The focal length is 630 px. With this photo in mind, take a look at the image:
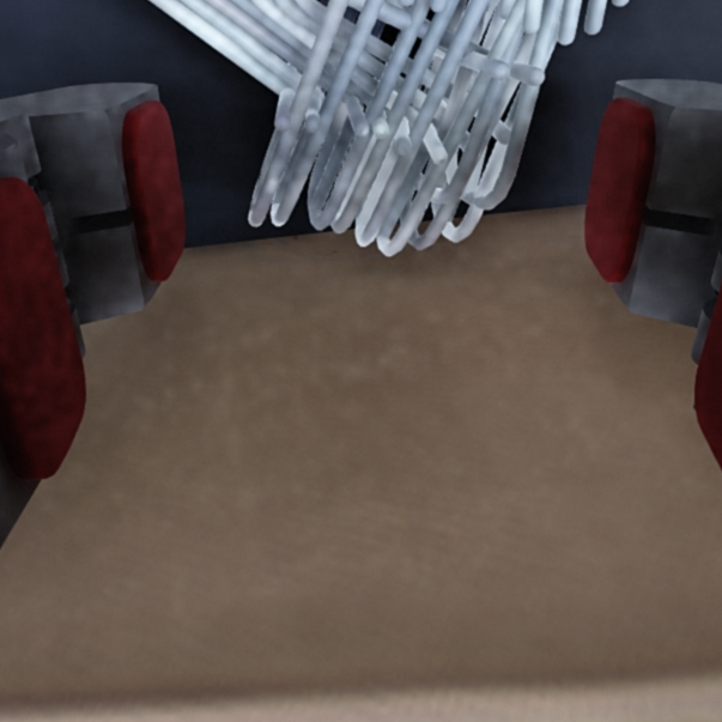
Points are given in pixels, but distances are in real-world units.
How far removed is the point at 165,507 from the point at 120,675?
0.094 feet

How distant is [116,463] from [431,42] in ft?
0.342

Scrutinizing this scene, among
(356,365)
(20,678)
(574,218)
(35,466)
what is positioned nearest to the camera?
(35,466)

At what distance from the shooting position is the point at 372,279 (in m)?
0.165

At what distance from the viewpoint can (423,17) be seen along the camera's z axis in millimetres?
126

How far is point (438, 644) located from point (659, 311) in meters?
0.066

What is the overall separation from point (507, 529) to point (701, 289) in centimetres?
5.1

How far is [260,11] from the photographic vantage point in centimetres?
13.4

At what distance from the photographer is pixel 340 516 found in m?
0.107

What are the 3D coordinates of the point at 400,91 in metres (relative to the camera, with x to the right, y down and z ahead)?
(0.008, -0.057, 0.135)

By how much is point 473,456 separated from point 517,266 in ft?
0.217

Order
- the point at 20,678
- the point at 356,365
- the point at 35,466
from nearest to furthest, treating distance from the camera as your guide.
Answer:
the point at 35,466, the point at 20,678, the point at 356,365

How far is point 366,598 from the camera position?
3.78 inches

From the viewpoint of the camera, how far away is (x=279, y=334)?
150mm

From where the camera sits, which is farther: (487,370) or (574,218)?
(574,218)

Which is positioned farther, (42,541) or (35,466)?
(42,541)

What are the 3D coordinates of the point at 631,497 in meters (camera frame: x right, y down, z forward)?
(0.044, 0.022, 0.103)

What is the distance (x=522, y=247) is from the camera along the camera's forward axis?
0.553 feet

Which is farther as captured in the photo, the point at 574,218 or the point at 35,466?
the point at 574,218

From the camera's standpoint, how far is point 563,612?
91 millimetres

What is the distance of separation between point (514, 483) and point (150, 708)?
6.5 centimetres

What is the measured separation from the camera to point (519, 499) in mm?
105

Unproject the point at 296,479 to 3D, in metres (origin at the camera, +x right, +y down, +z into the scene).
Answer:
(-0.012, 0.021, 0.114)
